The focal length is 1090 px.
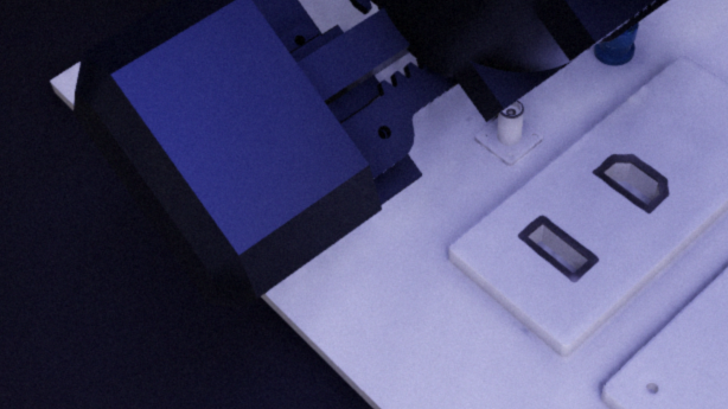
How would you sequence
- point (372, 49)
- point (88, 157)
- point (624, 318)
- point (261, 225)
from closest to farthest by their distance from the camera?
point (261, 225)
point (372, 49)
point (624, 318)
point (88, 157)

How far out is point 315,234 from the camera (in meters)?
0.223

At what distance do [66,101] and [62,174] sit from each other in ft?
0.106

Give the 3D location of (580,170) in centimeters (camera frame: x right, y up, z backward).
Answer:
(7.1, 1.1, -35.9)

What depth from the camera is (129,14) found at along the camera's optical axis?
0.435 m

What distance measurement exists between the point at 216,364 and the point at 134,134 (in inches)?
5.61

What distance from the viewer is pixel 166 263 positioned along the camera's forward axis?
0.365 meters

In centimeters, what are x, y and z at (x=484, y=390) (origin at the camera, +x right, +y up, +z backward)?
(3.6, -5.5, -32.5)

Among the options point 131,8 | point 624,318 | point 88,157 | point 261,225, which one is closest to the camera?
point 261,225

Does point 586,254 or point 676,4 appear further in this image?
point 676,4

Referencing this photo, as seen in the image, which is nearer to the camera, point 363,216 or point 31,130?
point 363,216

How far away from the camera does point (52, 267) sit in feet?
1.202

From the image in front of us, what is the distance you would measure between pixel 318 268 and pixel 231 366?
4.2 cm

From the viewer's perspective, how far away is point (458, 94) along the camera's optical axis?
392 mm

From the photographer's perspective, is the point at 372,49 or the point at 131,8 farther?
the point at 131,8

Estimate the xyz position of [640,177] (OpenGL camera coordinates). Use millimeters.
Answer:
(92, 9, -361)

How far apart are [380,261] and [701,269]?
0.102m

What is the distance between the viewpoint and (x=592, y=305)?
33.0 cm

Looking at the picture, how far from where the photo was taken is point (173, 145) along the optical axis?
0.213 meters

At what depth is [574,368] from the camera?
327 mm

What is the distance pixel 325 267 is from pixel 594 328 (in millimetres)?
87

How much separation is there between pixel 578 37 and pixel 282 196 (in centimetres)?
6.5

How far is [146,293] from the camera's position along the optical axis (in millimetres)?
358
